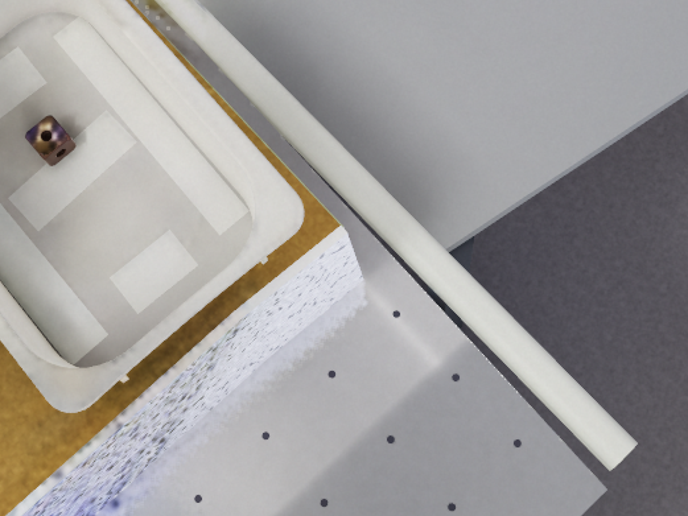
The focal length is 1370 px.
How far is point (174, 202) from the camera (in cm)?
139.4
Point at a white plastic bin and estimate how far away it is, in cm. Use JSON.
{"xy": [15, 41], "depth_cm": 146.4}
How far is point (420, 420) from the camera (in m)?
1.50
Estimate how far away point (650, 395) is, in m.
2.27
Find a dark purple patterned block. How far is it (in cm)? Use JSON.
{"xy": [53, 152], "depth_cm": 138.6}
